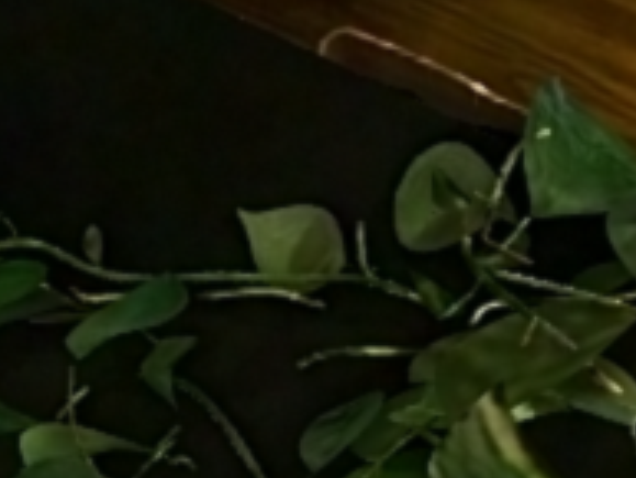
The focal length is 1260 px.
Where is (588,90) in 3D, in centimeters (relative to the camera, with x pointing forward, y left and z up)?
(220.8, -44.5, 24.1)

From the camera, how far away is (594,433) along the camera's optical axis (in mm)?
757

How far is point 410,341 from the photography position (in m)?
0.775

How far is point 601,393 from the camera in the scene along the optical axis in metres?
0.637

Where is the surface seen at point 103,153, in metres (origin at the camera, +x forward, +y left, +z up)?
(0.808, 0.138, 0.055)

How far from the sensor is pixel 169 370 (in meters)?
0.765

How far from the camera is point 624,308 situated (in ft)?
2.152

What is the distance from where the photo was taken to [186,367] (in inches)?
31.33

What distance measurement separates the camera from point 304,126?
2.588 ft

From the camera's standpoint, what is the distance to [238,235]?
79.3cm

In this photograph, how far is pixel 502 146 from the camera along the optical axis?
77.1cm
